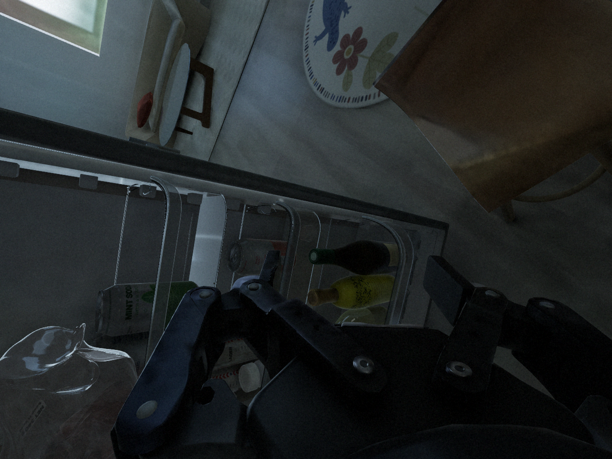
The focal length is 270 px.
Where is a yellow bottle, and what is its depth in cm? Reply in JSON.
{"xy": [352, 295], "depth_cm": 50.6}
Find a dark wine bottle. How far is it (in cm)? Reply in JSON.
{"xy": [378, 262], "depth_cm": 52.9}
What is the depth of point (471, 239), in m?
1.093
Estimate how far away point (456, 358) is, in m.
0.074
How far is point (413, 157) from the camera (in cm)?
131.0
